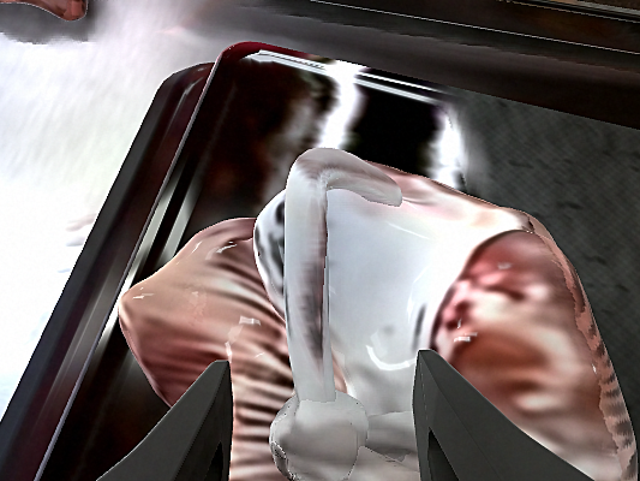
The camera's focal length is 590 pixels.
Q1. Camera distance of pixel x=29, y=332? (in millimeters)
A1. Around 330 mm

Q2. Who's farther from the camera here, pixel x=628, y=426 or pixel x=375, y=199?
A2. Pixel x=375, y=199

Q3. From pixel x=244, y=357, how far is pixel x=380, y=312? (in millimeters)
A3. Around 53 mm

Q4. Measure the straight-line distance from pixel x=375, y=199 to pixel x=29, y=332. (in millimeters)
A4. Around 239 mm

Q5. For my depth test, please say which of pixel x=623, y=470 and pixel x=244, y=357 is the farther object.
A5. Pixel x=244, y=357

